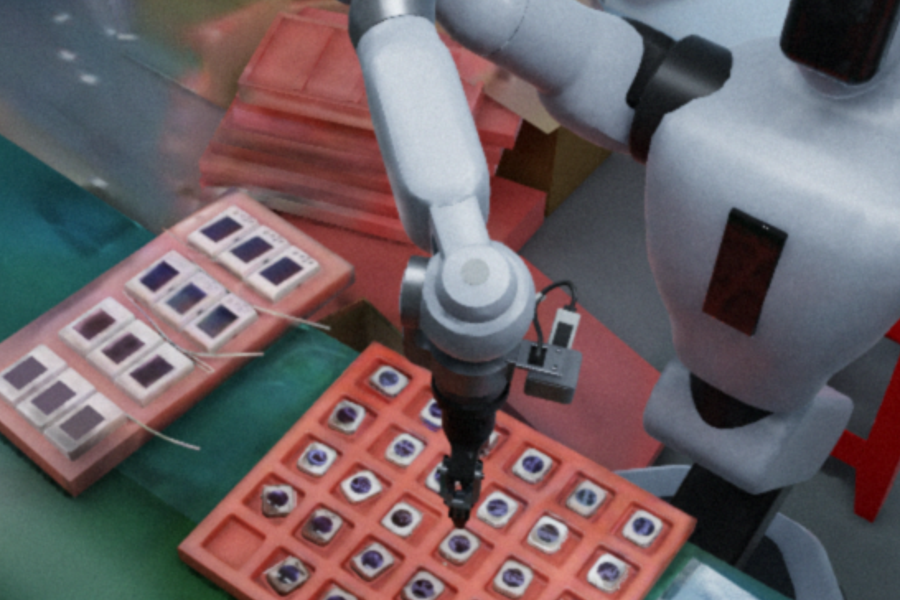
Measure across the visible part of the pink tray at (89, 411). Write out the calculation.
Actual size ≈ 49.1 cm
Opposite edges: (21, 450), (317, 242)
Apparent size = √((317 − 21)² + (450 − 242)²) = 362 px
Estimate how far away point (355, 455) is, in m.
1.595
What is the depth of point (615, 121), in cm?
131.5
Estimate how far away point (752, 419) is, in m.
1.529
